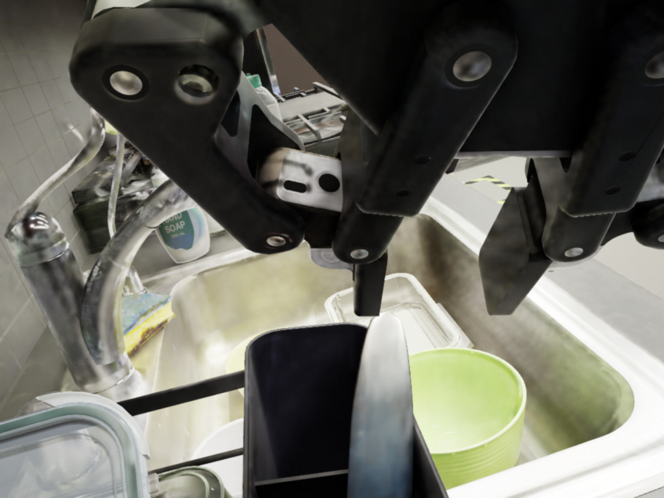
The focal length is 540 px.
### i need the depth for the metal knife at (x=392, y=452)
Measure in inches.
6.8 inches

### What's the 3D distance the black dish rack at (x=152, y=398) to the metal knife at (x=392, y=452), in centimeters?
14.6 centimeters

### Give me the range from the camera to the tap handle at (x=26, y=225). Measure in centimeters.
44.1 centimeters

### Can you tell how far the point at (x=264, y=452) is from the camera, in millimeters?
211 millimeters

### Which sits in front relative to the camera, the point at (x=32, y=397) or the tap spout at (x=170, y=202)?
the tap spout at (x=170, y=202)

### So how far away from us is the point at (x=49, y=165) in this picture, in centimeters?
88.2 centimeters

